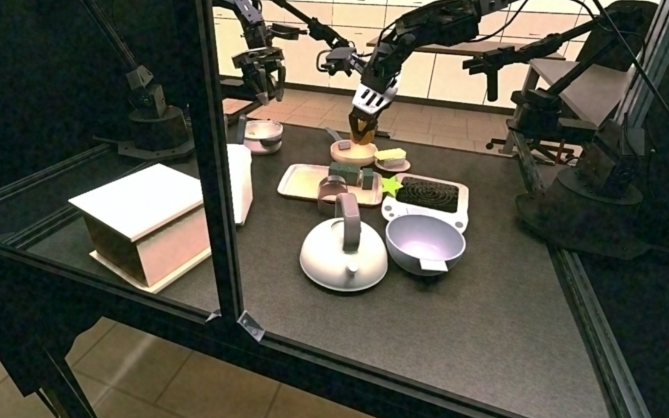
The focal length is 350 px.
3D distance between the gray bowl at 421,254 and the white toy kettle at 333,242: 17cm
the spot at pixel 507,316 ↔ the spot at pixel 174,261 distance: 48cm
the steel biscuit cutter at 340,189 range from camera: 70cm
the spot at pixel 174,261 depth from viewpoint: 51cm
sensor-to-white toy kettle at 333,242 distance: 51cm
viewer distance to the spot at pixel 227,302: 40cm
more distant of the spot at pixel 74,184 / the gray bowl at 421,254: the spot at pixel 74,184
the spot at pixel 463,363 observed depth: 44cm
